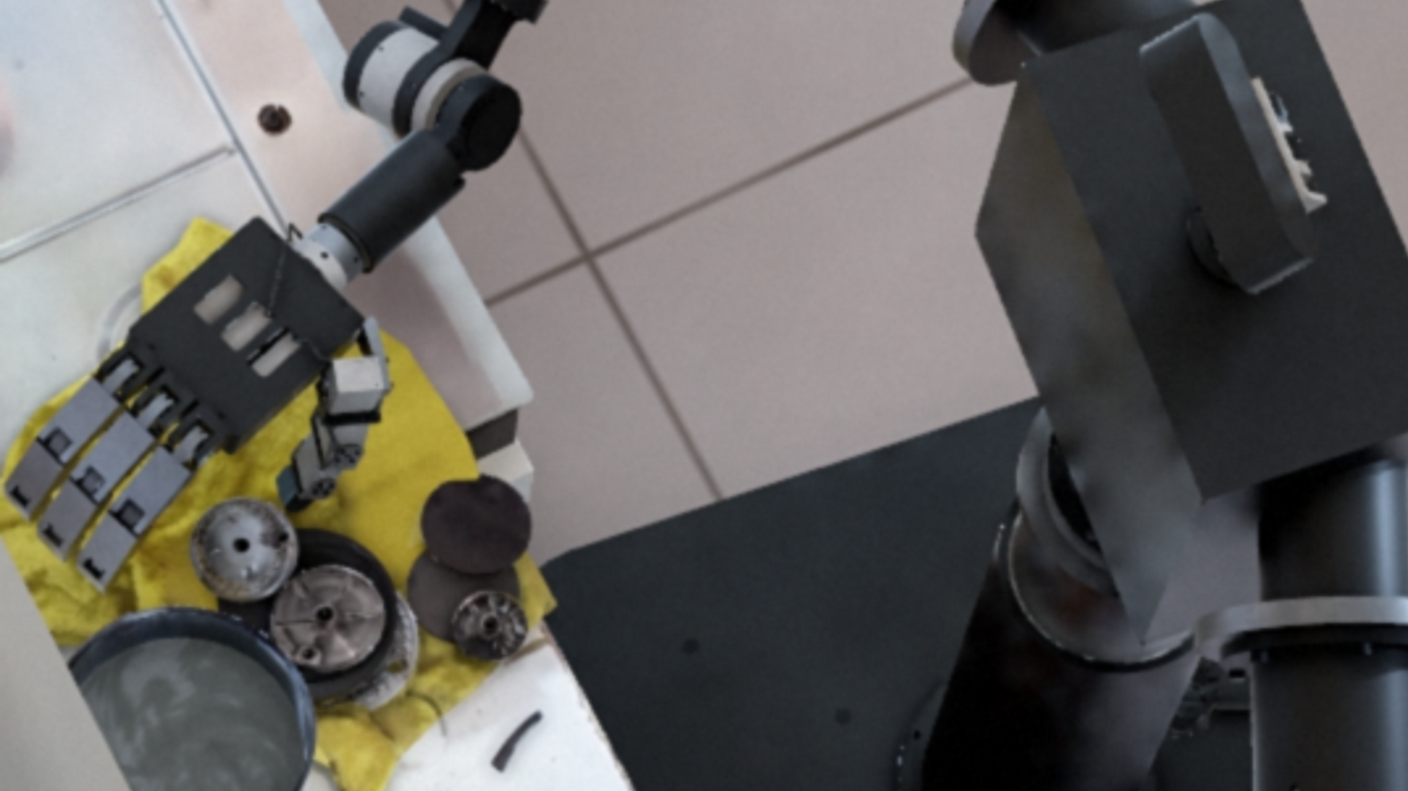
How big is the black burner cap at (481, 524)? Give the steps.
True size: about 7.4 cm
Opposite edges: (423, 538), (530, 514)
Size in pixels = sqrt((530 - 423)^2 + (538 - 514)^2) = 110 px
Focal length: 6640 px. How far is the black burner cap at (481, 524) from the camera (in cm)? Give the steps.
Depth = focal length * true size / size in pixels = 6640 * 7.4 / 110 = 446.7 cm
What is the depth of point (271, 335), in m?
4.25
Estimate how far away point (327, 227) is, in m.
4.29
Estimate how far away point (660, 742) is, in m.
4.90
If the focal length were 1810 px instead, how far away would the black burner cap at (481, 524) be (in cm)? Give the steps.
Depth = focal length * true size / size in pixels = 1810 * 7.4 / 110 = 121.8 cm
